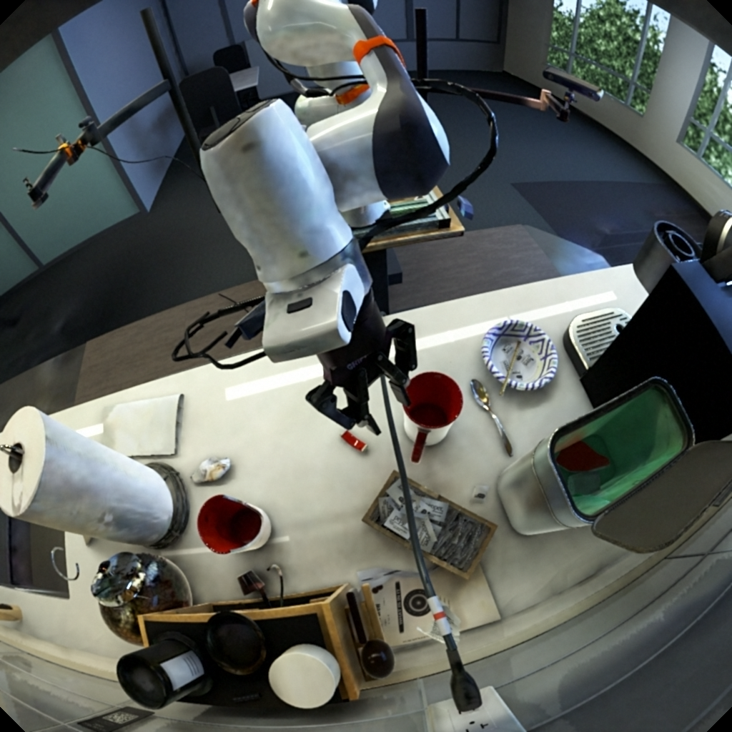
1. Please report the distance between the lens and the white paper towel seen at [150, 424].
609mm
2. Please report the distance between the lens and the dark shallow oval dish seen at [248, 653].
262mm
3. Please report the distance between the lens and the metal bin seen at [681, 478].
259mm
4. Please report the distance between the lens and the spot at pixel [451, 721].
179mm
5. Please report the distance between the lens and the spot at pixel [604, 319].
611mm
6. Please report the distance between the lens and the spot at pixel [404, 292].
1850mm
